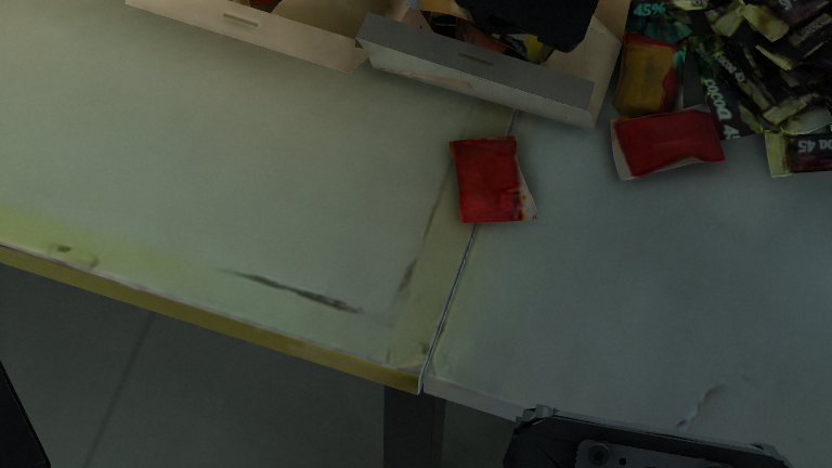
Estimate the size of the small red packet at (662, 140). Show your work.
Real size: about 5.8 cm
Edges: (613, 150), (716, 131)
Size in the image = sqrt((716 - 613)^2 + (150 - 131)^2) = 105 px
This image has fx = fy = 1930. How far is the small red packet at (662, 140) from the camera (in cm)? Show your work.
Depth = focal length * real size / size in the image = 1930 * 5.8 / 105 = 106.6 cm
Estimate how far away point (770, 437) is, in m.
0.989
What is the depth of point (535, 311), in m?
1.020
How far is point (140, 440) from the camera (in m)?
1.773
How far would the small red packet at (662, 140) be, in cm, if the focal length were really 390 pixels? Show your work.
Depth = focal length * real size / size in the image = 390 * 5.8 / 105 = 21.5 cm
